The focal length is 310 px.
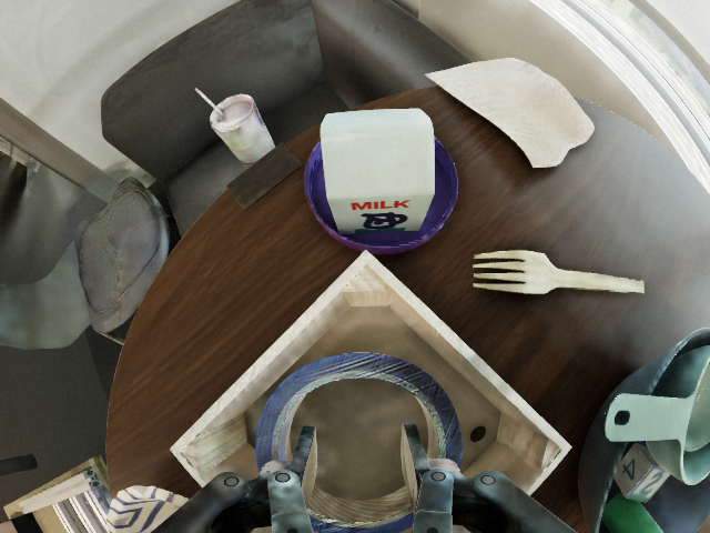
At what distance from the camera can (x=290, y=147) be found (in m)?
0.21

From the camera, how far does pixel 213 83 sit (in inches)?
32.08

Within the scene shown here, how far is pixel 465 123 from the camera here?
0.21m

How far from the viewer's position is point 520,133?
191 mm

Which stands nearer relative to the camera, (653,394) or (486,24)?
(653,394)

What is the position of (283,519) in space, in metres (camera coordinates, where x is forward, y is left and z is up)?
(0.071, 0.021, -0.076)

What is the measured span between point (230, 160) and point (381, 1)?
2.442 ft

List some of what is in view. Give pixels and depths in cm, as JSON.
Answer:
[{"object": "napkin", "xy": [494, 97], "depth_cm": 20.9}, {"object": "chair", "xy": [140, 230], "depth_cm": 92.7}, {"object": "fork", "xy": [535, 263], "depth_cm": 16.8}, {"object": "blue tape", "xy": [288, 398], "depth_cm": 13.0}]

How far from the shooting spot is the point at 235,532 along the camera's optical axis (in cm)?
8.2

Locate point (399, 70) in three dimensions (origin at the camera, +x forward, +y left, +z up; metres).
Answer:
(0.614, -0.103, 0.449)

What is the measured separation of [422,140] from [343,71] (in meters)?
0.94

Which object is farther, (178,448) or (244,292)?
(244,292)

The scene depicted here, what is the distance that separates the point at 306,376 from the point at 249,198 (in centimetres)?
12.9

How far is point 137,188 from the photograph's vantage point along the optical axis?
970 millimetres

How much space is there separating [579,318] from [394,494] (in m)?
0.16

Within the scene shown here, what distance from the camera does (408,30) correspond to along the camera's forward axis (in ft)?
2.08

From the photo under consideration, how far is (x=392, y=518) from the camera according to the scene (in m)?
0.11
